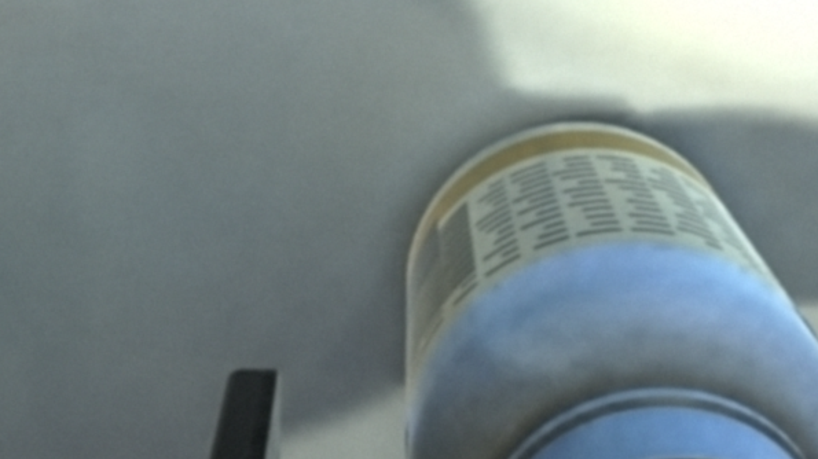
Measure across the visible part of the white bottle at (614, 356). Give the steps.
Physical size ≈ 4.8 cm
Opposite edges: (405, 410), (798, 310)
Size in pixels = √((798 - 405)² + (410 - 310)²) = 406 px
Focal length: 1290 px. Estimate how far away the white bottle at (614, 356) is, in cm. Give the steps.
Depth = focal length · physical size / size in pixels = 1290 · 4.8 / 406 = 15.3 cm
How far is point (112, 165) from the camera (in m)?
0.222
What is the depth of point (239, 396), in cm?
14.8
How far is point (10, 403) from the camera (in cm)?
24.2
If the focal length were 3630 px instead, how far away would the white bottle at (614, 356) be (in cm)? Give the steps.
Depth = focal length · physical size / size in pixels = 3630 · 4.8 / 406 = 42.9 cm
